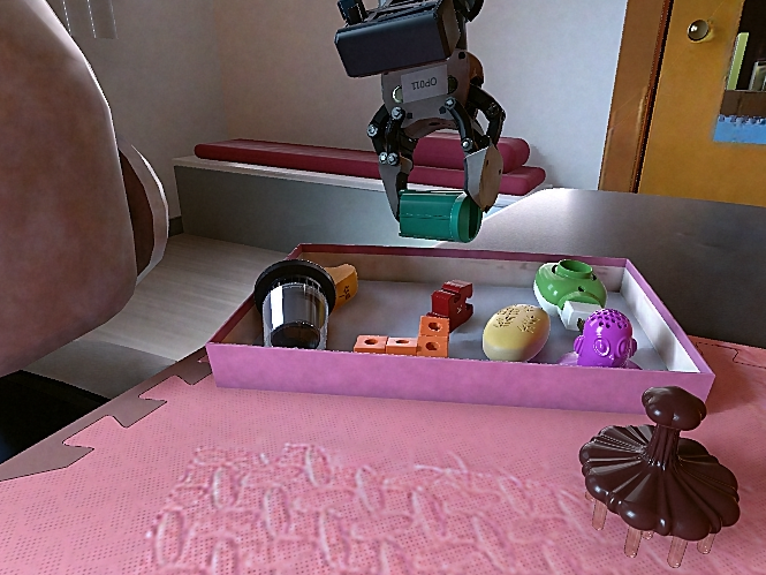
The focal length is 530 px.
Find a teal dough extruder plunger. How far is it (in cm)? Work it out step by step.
Pixel: (423, 219)
Opposite edges: (398, 214), (482, 217)
Span in the image = √((482 − 398)² + (217 − 214)²) = 84 px
Physical span ≈ 6.9 cm
Distance = focal length × physical span ÷ span in the image = 530 × 6.9 ÷ 84 = 43.5 cm
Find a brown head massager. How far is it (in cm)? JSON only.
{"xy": [680, 491], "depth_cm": 21.3}
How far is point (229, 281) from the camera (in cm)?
196.3
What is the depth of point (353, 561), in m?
0.22
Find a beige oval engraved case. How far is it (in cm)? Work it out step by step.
Pixel: (509, 333)
Opposite edges: (483, 331), (549, 335)
Span in the image = √((549 − 483)² + (335 − 331)²) = 66 px
Physical span ≈ 4.7 cm
Distance = focal length × physical span ÷ span in the image = 530 × 4.7 ÷ 66 = 37.7 cm
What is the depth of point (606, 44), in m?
1.85
